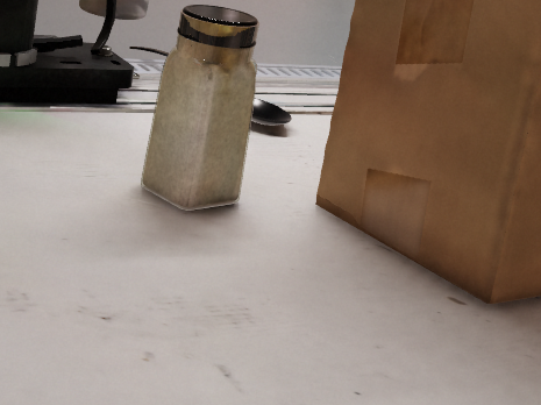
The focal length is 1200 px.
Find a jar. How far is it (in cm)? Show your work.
Position in the image: (210, 168)
Edges: (186, 210), (217, 24)
Size in the image = sqrt((217 - 186)^2 + (210 - 24)^2) = 189 px
True size: about 10.3 cm
Depth = focal length * true size / size in the image = 1200 * 10.3 / 189 = 65.4 cm
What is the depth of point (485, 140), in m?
0.585
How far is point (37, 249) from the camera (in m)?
0.571
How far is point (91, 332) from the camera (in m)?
0.497
